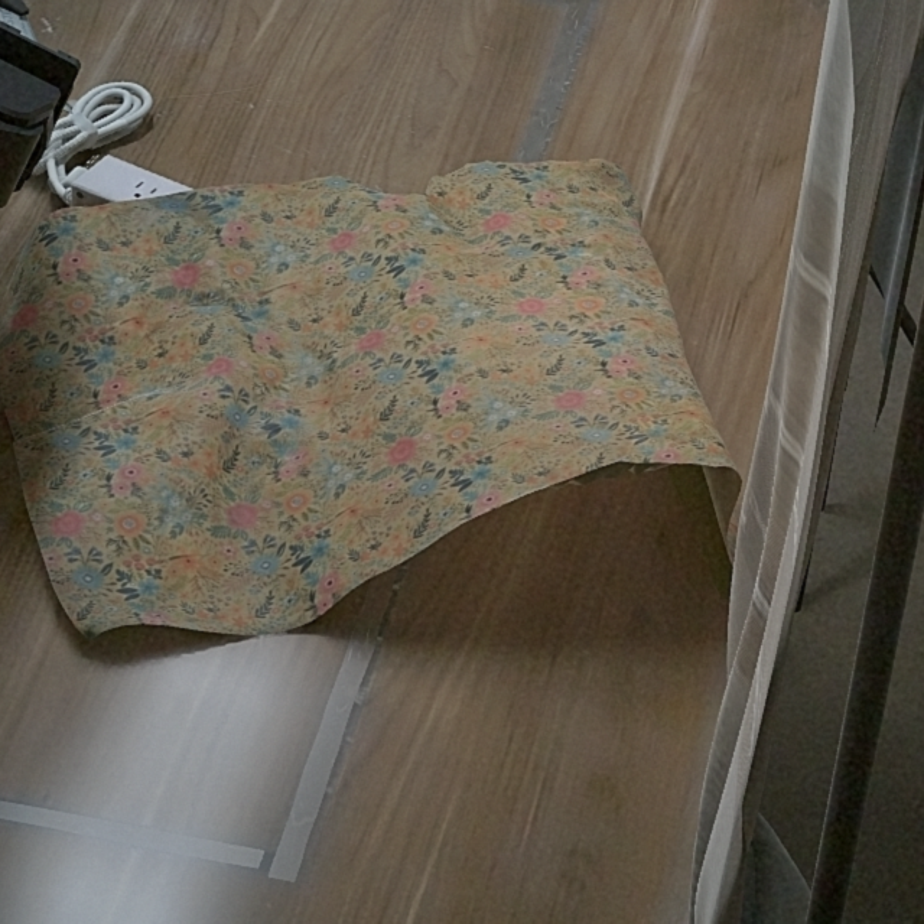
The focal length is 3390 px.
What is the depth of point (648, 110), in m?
2.743
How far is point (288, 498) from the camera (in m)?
2.285
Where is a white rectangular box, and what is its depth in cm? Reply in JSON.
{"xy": [134, 185], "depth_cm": 250.5}
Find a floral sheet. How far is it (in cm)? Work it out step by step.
Pixel: (429, 342)
Edges: (10, 425), (691, 373)
Size in the image = sqrt((691 - 10)^2 + (425 - 373)^2) = 683 px
True size: about 47.6 cm
Distance = focal length * true size / size in the image = 3390 * 47.6 / 683 = 236.3 cm
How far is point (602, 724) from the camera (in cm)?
218.9
